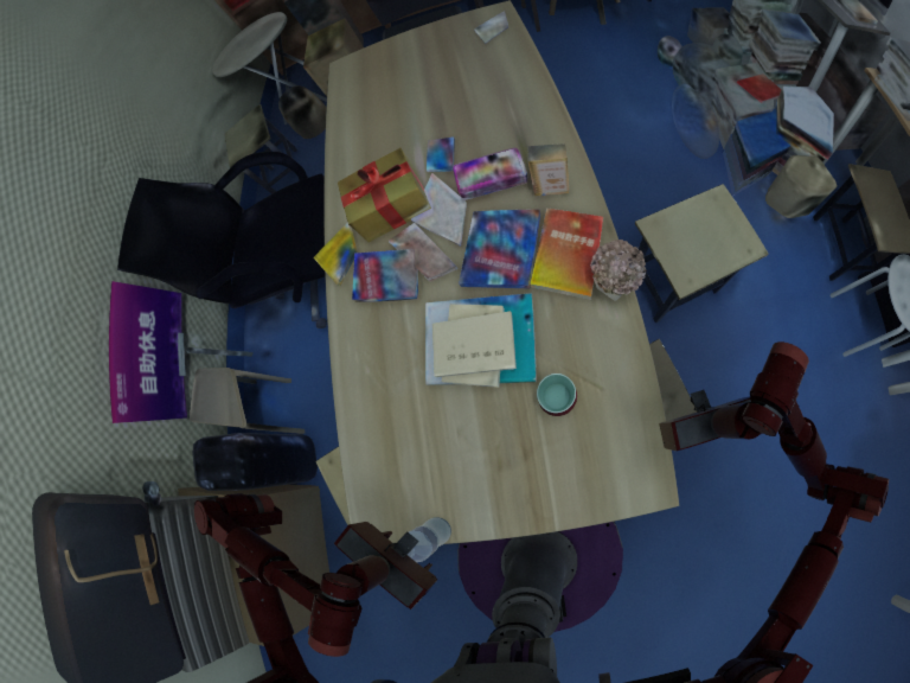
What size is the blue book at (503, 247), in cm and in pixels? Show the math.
Actual size: about 17.3 cm
Opposite edges: (467, 243), (535, 252)
Size in the image = sqrt((535 - 467)^2 + (252 - 243)^2) = 69 px
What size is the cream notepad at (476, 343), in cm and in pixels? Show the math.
Actual size: about 18.4 cm
Opposite edges: (433, 348), (514, 339)
Size in the image = sqrt((514 - 433)^2 + (348 - 339)^2) = 81 px
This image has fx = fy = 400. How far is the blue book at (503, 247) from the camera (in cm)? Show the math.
Depth = focal length * actual size / size in the image = 400 * 17.3 / 69 = 100.3 cm
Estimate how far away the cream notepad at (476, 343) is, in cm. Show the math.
Depth = focal length * actual size / size in the image = 400 * 18.4 / 81 = 90.9 cm
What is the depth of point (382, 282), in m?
1.033
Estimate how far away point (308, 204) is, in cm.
153.4
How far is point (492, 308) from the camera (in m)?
0.919
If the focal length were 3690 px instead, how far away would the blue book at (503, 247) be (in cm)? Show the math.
Depth = focal length * actual size / size in the image = 3690 * 17.3 / 69 = 925.2 cm
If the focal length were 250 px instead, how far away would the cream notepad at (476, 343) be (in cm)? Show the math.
Depth = focal length * actual size / size in the image = 250 * 18.4 / 81 = 56.8 cm
